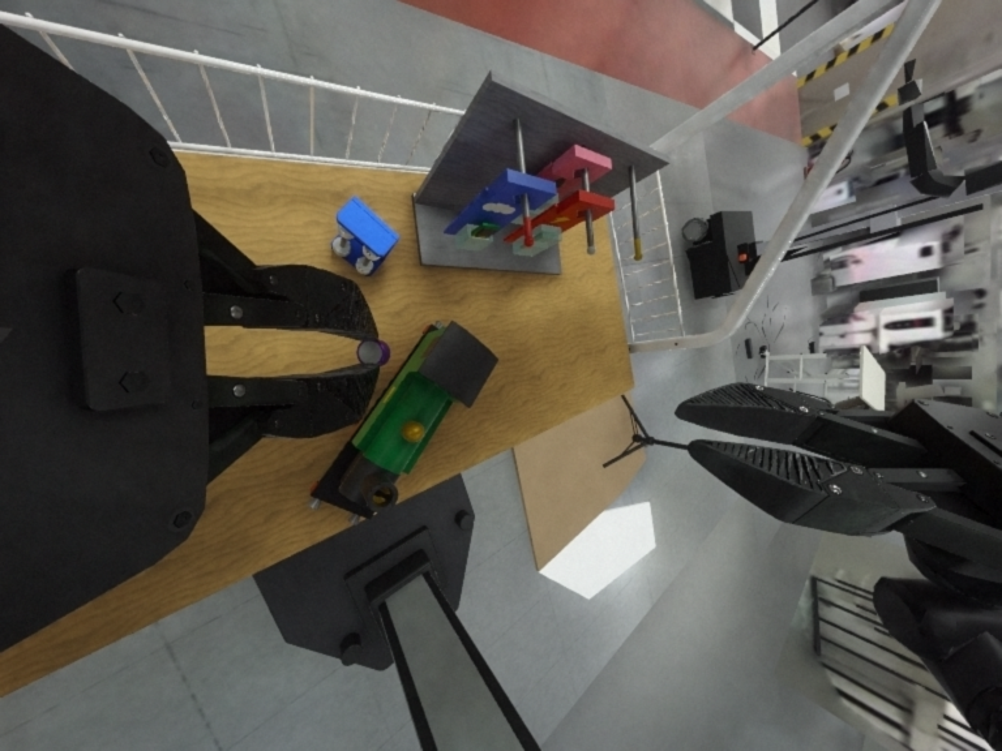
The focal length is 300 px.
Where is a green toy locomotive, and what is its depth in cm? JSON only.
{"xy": [415, 407], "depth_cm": 21.8}
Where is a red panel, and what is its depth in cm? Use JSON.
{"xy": [555, 218], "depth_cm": 25.3}
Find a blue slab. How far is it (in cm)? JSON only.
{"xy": [483, 209], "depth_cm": 22.4}
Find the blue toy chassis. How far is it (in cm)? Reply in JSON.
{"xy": [367, 244], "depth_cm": 21.7}
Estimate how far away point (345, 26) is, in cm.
110.1
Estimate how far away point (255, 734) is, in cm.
95.4
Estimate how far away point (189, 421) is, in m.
0.060
